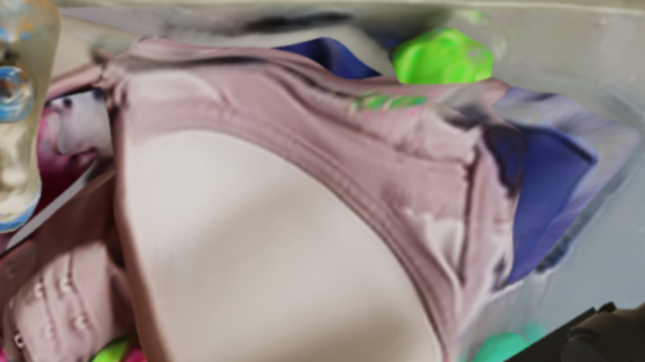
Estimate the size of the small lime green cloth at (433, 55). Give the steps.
Real span: about 4.7 cm
Opposite edges: (389, 55), (492, 55)
Span in pixels = 492 - 389 = 103 px
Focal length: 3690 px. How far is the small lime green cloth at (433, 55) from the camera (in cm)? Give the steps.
Distance = focal length * real span / span in pixels = 3690 * 4.7 / 103 = 168.4 cm
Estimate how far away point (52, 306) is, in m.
1.58
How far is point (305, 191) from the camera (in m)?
1.63
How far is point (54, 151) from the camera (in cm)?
163.7
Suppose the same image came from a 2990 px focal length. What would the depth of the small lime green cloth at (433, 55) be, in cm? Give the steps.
Distance = focal length * real span / span in pixels = 2990 * 4.7 / 103 = 136.4 cm
